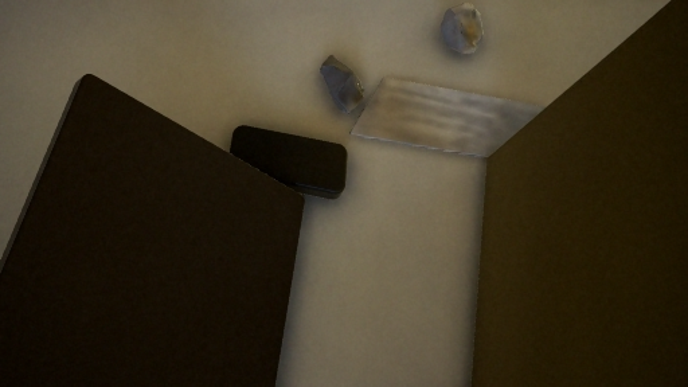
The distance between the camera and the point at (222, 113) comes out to 34.0 centimetres.
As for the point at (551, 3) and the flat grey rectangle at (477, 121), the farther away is the point at (551, 3).
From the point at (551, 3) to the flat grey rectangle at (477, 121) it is 17.3 centimetres.
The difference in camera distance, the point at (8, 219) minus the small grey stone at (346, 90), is -5.9 centimetres.
